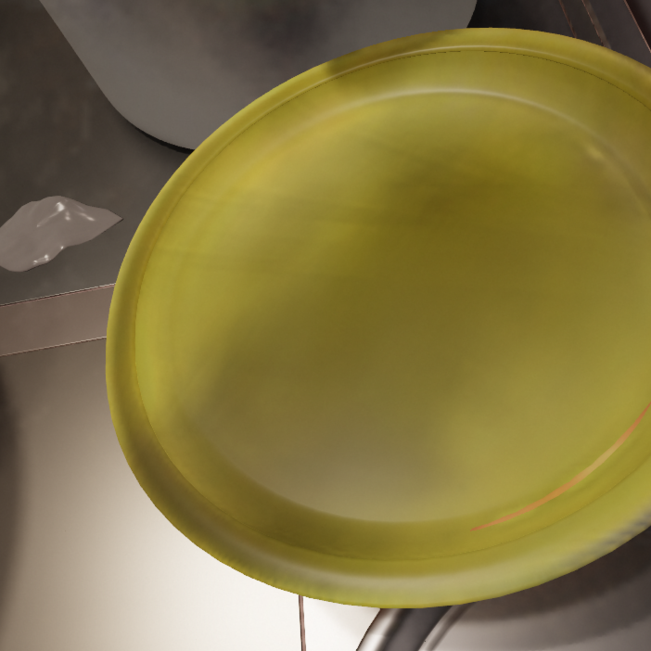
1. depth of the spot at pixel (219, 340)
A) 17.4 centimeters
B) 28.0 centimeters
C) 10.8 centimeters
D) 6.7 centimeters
B
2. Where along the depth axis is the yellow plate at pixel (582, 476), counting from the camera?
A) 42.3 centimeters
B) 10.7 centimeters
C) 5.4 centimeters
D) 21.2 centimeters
D
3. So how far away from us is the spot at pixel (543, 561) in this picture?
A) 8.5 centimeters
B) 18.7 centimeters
B
